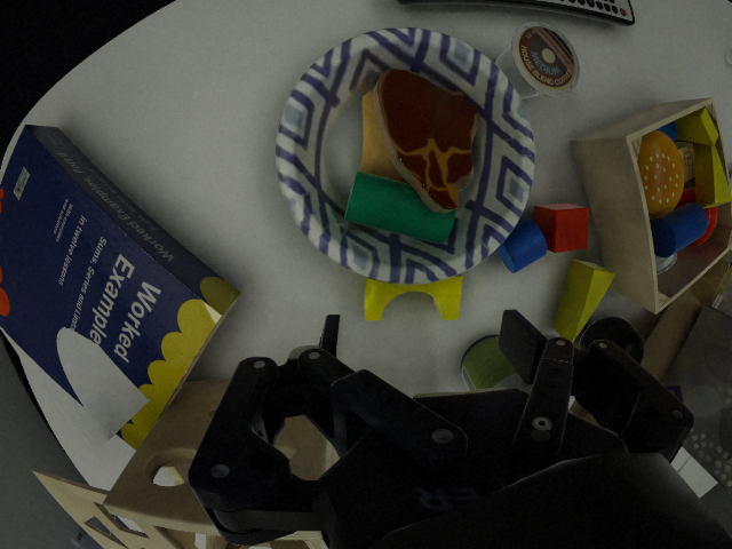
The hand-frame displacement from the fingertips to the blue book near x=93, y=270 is 0.22 meters left, 0.02 meters up and 0.02 meters forward.
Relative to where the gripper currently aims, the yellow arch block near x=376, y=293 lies 0.02 meters left and 0.00 meters up.
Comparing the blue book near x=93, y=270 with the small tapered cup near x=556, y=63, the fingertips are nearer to the small tapered cup.
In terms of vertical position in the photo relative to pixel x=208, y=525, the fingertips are further up.
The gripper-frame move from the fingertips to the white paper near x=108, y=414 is 0.25 meters left, 0.11 meters down and 0.02 meters forward.
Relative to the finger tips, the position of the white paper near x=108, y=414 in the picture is lower.
